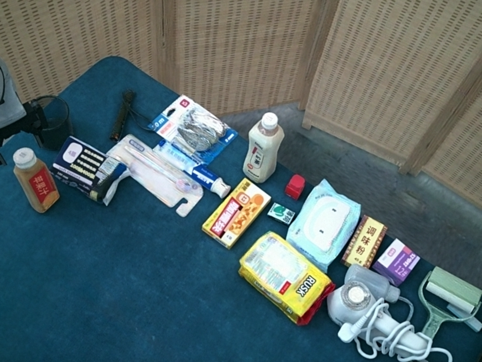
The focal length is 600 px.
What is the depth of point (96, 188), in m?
1.26
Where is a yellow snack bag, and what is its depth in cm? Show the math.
Position in the image: (301, 278)
Endpoints: (250, 247), (319, 306)
Size in pixels = sqrt((319 - 250)^2 + (306 - 247)^2) = 91 px
Physical size ≈ 17.9 cm
Distance = focal length * physical size / size in pixels = 600 * 17.9 / 91 = 118.0 cm
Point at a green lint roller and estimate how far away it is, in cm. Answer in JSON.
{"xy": [437, 285], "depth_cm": 122.3}
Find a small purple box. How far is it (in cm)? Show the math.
Position in the image: (393, 259)
Endpoints: (384, 252), (409, 273)
Size in pixels = sqrt((409 - 384)^2 + (273 - 252)^2) = 33 px
Physical size ≈ 6.5 cm
Distance = focal length * physical size / size in pixels = 600 * 6.5 / 33 = 118.2 cm
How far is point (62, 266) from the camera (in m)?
1.23
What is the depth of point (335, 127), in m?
2.26
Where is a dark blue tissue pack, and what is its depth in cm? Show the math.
Position in the image: (81, 167)
Endpoints: (58, 152), (116, 186)
Size in pixels = sqrt((116 - 58)^2 + (186 - 152)^2) = 67 px
Physical size ≈ 14.8 cm
Distance = focal length * physical size / size in pixels = 600 * 14.8 / 67 = 132.5 cm
